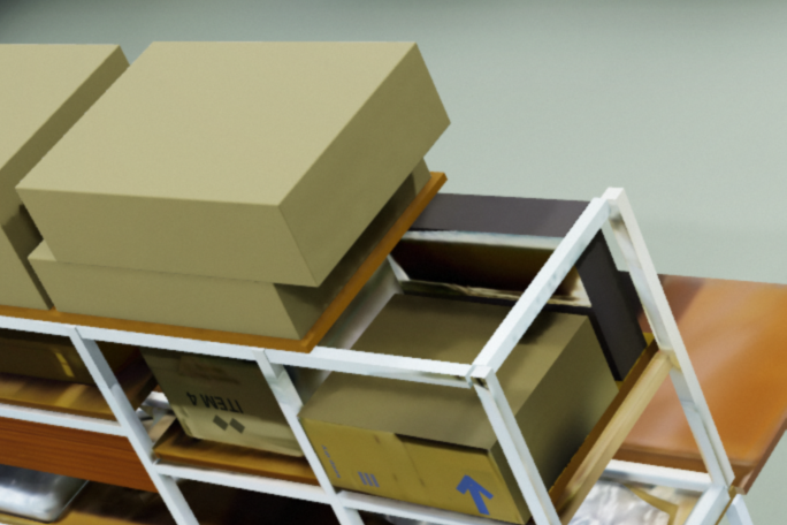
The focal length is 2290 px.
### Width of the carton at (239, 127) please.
Around 65 cm, I'd say.

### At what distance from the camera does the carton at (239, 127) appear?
The carton at (239, 127) sits about 368 cm away.

